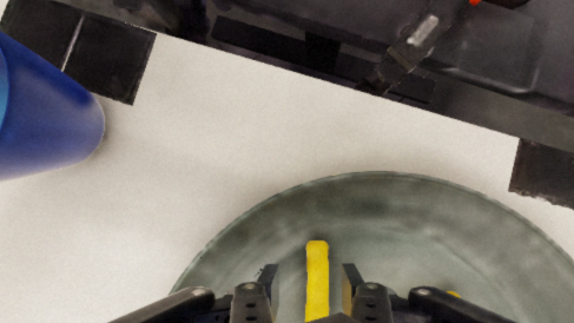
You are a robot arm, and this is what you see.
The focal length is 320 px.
Determine the left-right offset of the yellow stick at (317, 272) from the fingertips. Tell me briefly. Probably 0.4 centimeters right.
How deep is the yellow stick at (317, 272) relative to the fingertips, in the gripper's pointing direction? Tell me briefly. About 0.7 centimeters along the axis.
Is the point at (541, 183) rightward of where the gripper currently is? Write 1 for yes and 0 for no. 1
my fingertips and the point at (216, 153): how far apart? Tell me briefly. 9.6 centimeters in a straight line.
How far does the hand have to reach forward to get level with the point at (541, 183)? Tell me briefly. Close to 2.6 centimeters.
Up or down, and how much, to bring the fingers in line with the yellow stick at (317, 272) in the wrist camera picture? Answer in a sentence. Go 0.3 centimeters up.
Up-down offset from the TCP line to the point at (541, 183), per the wrist camera? Tell me briefly. Estimate: 5.2 centimeters up.
